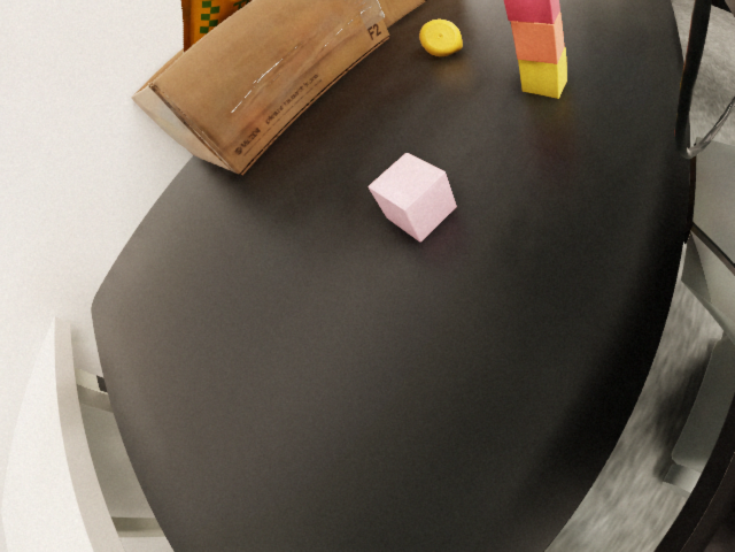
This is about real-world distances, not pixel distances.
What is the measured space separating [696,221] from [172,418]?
0.513m

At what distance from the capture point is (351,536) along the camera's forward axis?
0.133 metres

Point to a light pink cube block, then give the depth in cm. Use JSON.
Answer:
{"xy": [426, 198], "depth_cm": 18.1}

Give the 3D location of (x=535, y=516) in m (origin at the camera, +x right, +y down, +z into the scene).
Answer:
(0.077, 0.110, 0.107)

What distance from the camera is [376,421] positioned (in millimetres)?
161

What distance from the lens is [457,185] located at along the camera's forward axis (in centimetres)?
21.2

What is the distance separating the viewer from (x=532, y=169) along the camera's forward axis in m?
0.193

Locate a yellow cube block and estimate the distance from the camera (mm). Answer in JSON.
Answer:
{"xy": [543, 83], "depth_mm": 210}

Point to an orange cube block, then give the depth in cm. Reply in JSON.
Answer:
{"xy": [533, 41], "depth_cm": 18.1}

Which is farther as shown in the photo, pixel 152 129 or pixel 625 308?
pixel 152 129

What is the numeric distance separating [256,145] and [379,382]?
0.291 metres

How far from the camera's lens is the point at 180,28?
1.118 ft

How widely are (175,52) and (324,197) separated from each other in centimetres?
39.1

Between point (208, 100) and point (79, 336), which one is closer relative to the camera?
point (208, 100)

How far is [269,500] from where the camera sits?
0.520ft

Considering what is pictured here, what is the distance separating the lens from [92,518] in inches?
6.07

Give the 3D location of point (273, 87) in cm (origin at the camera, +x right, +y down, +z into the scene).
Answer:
(-10.3, -20.7, 30.9)

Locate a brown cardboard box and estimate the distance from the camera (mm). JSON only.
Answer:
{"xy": [214, 86], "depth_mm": 262}

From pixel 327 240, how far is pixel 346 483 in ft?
0.529

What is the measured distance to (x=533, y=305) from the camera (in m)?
0.156

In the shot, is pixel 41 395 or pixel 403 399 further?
pixel 41 395
